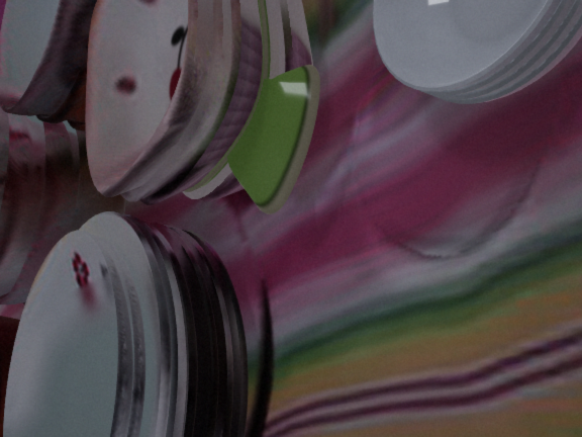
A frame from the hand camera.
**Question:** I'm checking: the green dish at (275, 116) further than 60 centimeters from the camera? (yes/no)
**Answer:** no

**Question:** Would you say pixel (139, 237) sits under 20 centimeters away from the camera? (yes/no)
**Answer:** no

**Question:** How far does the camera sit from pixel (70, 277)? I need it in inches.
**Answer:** 15.0 inches

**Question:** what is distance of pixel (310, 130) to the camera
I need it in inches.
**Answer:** 10.8 inches

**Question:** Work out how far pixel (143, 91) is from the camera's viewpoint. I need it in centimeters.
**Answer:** 34.9 centimeters

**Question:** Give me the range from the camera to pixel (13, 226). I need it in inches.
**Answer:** 16.3 inches

